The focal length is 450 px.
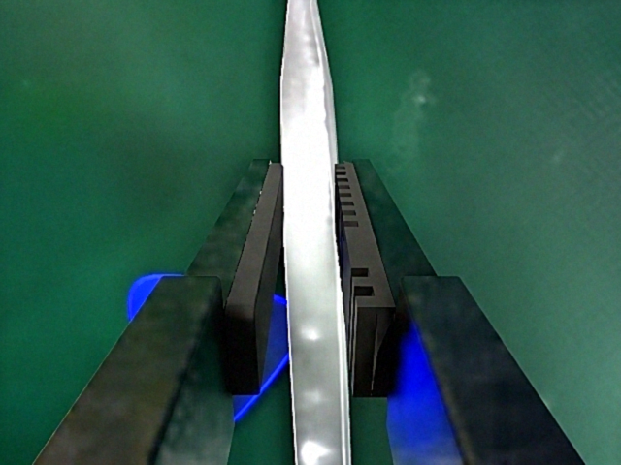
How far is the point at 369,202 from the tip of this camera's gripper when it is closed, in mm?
27

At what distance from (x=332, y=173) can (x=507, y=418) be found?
0.228ft

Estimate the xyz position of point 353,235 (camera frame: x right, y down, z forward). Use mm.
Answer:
(6, 0, 60)

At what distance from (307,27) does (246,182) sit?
39 millimetres

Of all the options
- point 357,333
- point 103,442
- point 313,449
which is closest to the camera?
point 103,442

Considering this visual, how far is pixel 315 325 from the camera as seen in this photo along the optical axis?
89mm

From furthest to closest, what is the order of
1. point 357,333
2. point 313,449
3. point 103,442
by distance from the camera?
point 313,449 > point 357,333 > point 103,442

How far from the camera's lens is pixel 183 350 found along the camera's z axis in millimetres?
33

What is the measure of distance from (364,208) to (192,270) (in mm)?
29

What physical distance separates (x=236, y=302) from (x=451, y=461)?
2.6cm

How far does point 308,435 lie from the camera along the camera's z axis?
0.287ft

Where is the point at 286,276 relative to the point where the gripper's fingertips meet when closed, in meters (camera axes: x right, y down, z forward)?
(-0.005, 0.018, -0.006)

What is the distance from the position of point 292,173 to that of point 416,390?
62mm

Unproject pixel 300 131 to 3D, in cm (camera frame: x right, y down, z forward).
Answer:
(-0.2, -2.1, 9.3)

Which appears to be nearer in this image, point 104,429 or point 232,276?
point 104,429

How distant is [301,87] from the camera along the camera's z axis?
0.094 metres

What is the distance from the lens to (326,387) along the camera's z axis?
0.290 ft

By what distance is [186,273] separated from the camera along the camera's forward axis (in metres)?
0.051

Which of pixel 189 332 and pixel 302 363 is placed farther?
pixel 302 363

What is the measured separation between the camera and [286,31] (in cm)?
9.5

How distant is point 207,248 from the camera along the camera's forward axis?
57 mm

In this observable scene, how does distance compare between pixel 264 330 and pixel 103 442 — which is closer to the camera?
pixel 103 442

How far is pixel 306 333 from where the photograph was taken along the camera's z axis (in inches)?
3.51

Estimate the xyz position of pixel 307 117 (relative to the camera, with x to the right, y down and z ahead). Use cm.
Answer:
(-0.1, -2.4, 9.3)

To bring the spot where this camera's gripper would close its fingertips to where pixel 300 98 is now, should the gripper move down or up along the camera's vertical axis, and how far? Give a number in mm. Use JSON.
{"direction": "up", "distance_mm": 18}

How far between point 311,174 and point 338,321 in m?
0.030
